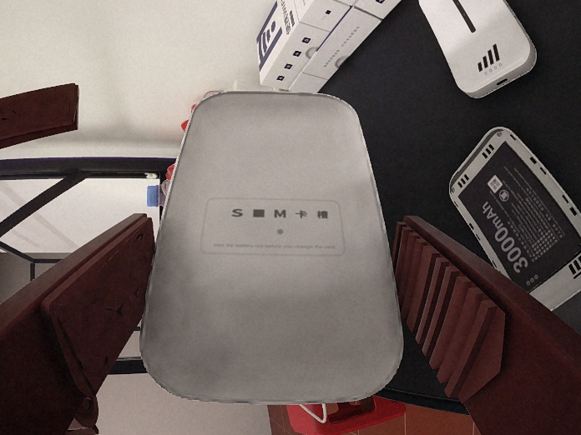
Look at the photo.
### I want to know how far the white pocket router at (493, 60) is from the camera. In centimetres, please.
13.8 centimeters

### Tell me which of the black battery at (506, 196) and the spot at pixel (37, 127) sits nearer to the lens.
the spot at pixel (37, 127)

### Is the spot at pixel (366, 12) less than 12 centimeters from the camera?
no

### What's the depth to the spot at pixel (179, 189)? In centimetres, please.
8.7 centimeters

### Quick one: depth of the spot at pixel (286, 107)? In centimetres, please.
11.3 centimeters

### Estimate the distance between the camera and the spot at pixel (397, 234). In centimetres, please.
7.3 centimeters

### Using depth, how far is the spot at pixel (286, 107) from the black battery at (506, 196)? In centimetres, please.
13.2 centimeters

